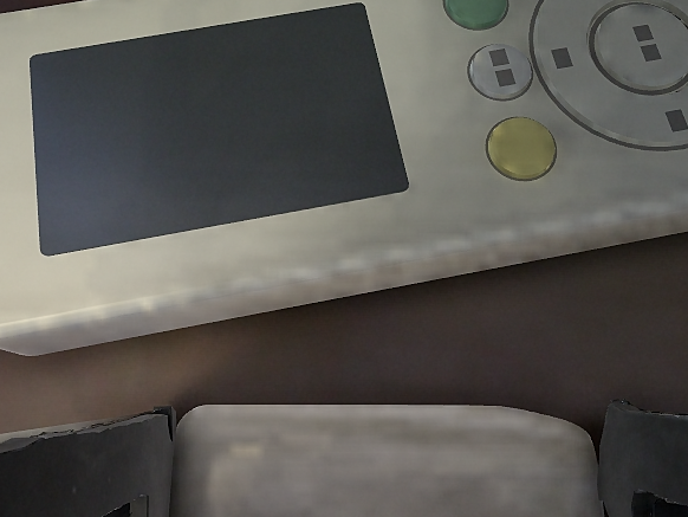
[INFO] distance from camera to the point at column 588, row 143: 8 centimeters
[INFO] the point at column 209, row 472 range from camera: 9 centimeters
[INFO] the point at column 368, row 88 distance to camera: 9 centimeters
